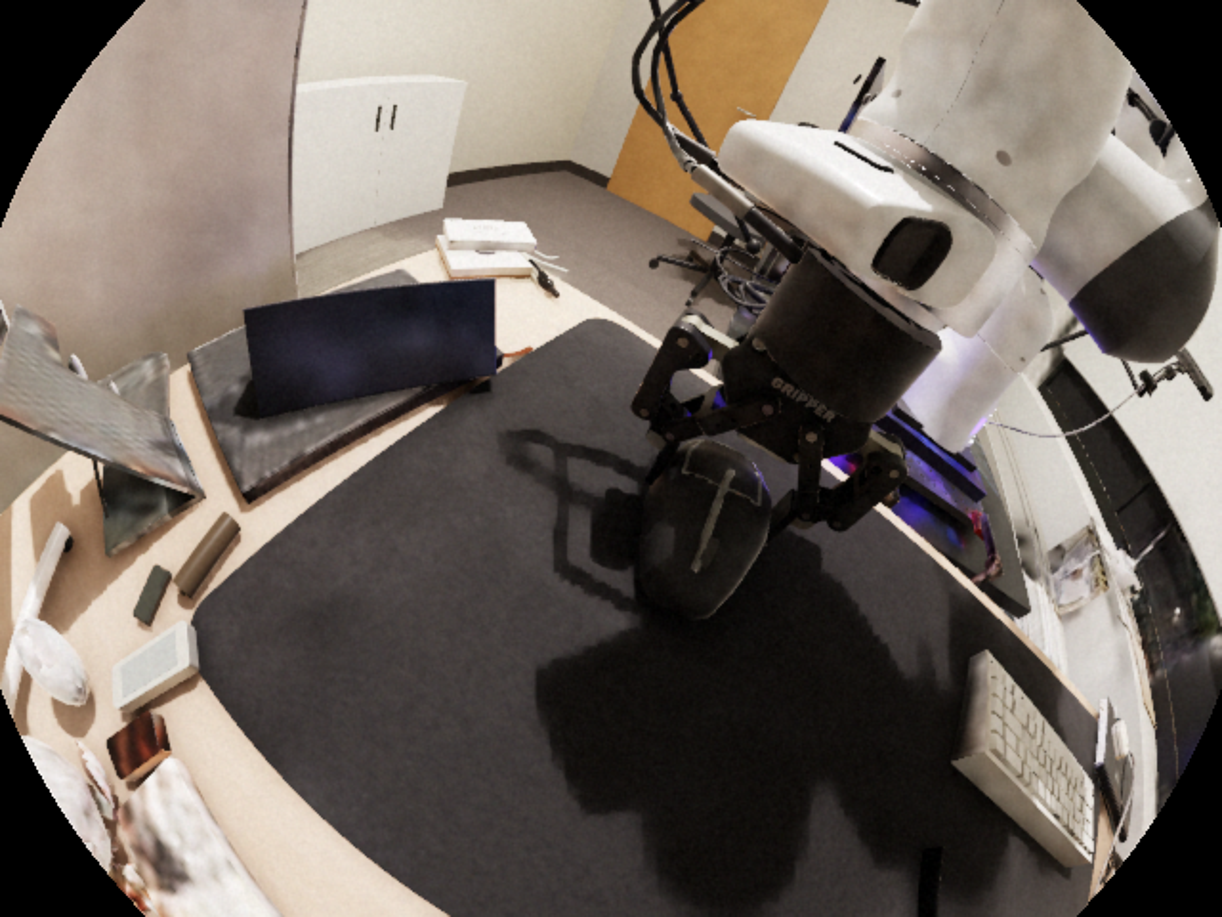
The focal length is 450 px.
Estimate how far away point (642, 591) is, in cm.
23.9
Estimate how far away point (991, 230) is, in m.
0.092
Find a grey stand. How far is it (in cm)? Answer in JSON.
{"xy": [130, 444], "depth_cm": 13.7}
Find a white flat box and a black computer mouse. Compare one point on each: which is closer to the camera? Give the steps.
White flat box: pixel (451, 258), depth ~ 37.2 cm
Black computer mouse: pixel (724, 537), depth ~ 22.6 cm
Compare the depths: 22.6 < 37.2
Closer to the camera: black computer mouse
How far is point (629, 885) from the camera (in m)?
0.137
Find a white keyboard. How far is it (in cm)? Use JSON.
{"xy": [982, 749], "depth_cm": 19.3}
